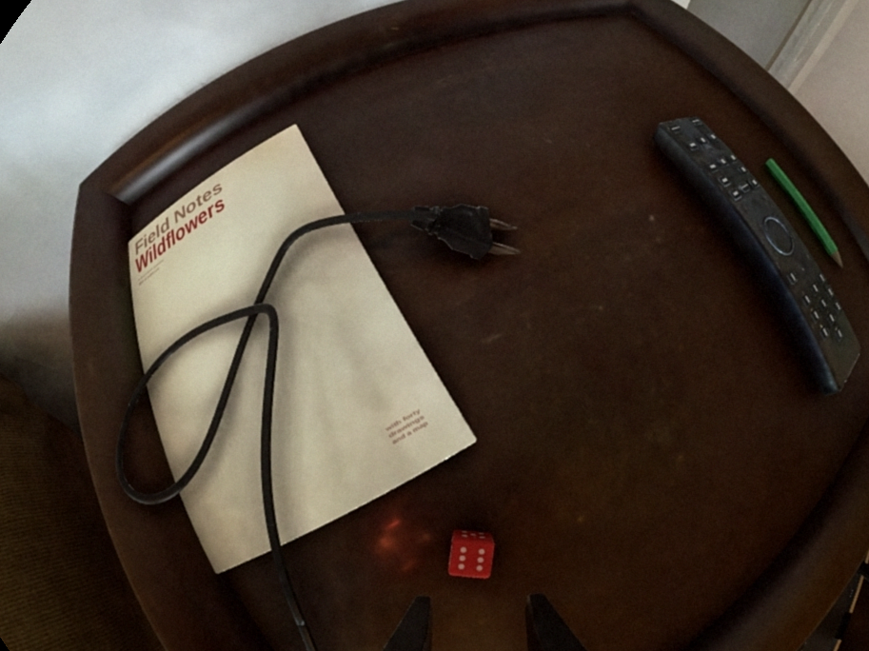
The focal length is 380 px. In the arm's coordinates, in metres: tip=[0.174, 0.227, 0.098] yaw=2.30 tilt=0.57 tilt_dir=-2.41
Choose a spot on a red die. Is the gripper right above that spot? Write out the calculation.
Red die: pixel (473, 553)
Where the gripper would land: (475, 569)
Gap right in the picture ≈ -0.001 m
Gap up in the picture ≈ 0.011 m
Picture right, in the arm's axes = (cos(yaw), sin(yaw)) = (cos(2.30), sin(2.30)) = (-0.666, 0.746)
Picture up, in the arm's axes = (-sin(yaw), cos(yaw)) = (-0.746, -0.666)
Move = gap right · picture right + gap up · picture up = -0.001 · (-0.666, 0.746) + 0.011 · (-0.746, -0.666) = (-0.008, -0.008) m
Goal = tip + move = (0.174, 0.227) + (-0.008, -0.008) = (0.166, 0.219) m
Distance to move = √((-0.008)² + (-0.008)²) = 0.011 m
Lined up (within 0.02 m)? 0.011 < 0.02, so yes
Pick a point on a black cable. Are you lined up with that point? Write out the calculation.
Black cable: pixel (468, 236)
Where the gripper would land: (475, 569)
Gap right in the picture ≈ -0.003 m
Gap up in the picture ≈ 0.124 m
Picture right, in the arm's axes = (cos(yaw), sin(yaw)) = (cos(2.30), sin(2.30)) = (-0.666, 0.746)
Picture up, in the arm's axes = (-sin(yaw), cos(yaw)) = (-0.746, -0.666)
Move = gap right · picture right + gap up · picture up = -0.003 · (-0.666, 0.746) + 0.124 · (-0.746, -0.666) = (-0.091, -0.085) m
Goal = tip + move = (0.174, 0.227) + (-0.091, -0.085) = (0.083, 0.142) m
Distance to move = √((-0.091)² + (-0.085)²) = 0.125 m
Lined up (within 0.02 m)? 0.125 ≥ 0.02, so no
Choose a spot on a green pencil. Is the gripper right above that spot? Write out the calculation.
Green pencil: pixel (799, 200)
Where the gripper would land: (475, 569)
Gap right in the picture ≈ 0.216 m
Gap up in the picture ≈ 0.181 m
Picture right, in the arm's axes = (cos(yaw), sin(yaw)) = (cos(2.30), sin(2.30)) = (-0.666, 0.746)
Picture up, in the arm's axes = (-sin(yaw), cos(yaw)) = (-0.746, -0.666)
Move = gap right · picture right + gap up · picture up = 0.216 · (-0.666, 0.746) + 0.181 · (-0.746, -0.666) = (-0.279, 0.041) m
Goal = tip + move = (0.174, 0.227) + (-0.279, 0.041) = (-0.105, 0.268) m
Distance to move = √((-0.279)² + 0.041²) = 0.282 m
Lined up (within 0.02 m)? 0.282 ≥ 0.02, so no
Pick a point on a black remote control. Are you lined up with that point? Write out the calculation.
Black remote control: pixel (685, 146)
Where the gripper would land: (475, 569)
Gap right in the picture ≈ 0.112 m
Gap up in the picture ≈ 0.188 m
Picture right, in the arm's axes = (cos(yaw), sin(yaw)) = (cos(2.30), sin(2.30)) = (-0.666, 0.746)
Picture up, in the arm's axes = (-sin(yaw), cos(yaw)) = (-0.746, -0.666)
Move = gap right · picture right + gap up · picture up = 0.112 · (-0.666, 0.746) + 0.188 · (-0.746, -0.666) = (-0.215, -0.042) m
Goal = tip + move = (0.174, 0.227) + (-0.215, -0.042) = (-0.041, 0.185) m
Distance to move = √((-0.215)² + (-0.042)²) = 0.219 m
Lined up (within 0.02 m)? 0.219 ≥ 0.02, so no
